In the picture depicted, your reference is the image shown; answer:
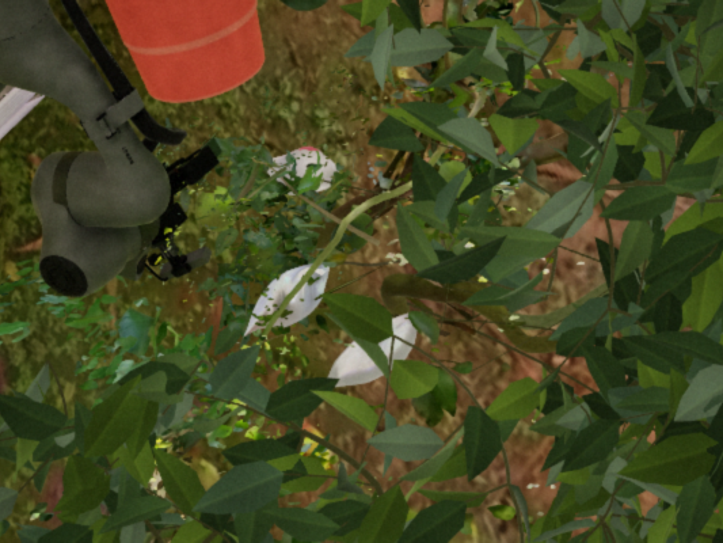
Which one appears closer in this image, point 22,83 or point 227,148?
point 22,83

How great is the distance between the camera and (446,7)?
177.80 inches

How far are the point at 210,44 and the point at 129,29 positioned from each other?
138mm

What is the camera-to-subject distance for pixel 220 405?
13.865 ft

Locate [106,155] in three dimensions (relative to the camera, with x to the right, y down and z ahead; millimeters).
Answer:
(-316, -144, 3915)

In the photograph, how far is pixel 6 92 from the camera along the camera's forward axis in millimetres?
4656

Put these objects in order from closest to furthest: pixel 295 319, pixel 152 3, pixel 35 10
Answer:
pixel 35 10 → pixel 295 319 → pixel 152 3

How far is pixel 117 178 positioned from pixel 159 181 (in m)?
0.059

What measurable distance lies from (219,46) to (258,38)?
10.0 cm

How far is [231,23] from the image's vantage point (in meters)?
5.212

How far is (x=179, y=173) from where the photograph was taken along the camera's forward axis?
13.629 feet

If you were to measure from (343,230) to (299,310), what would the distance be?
0.209 m

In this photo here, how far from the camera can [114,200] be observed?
393.7 centimetres

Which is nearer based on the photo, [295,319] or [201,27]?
[295,319]

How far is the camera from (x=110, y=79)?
3893 millimetres

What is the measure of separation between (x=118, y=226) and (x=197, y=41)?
1.263 meters

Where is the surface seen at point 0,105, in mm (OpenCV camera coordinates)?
(-527, -243, 4613)

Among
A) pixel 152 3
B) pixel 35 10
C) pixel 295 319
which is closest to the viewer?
pixel 35 10

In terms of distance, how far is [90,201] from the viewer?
155.75 inches

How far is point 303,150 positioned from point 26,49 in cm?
92.9

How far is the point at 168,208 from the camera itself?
414.8 centimetres

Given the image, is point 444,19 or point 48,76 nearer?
point 48,76

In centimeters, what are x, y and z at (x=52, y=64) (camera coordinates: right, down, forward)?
(-37.8, -25.3, 385.8)
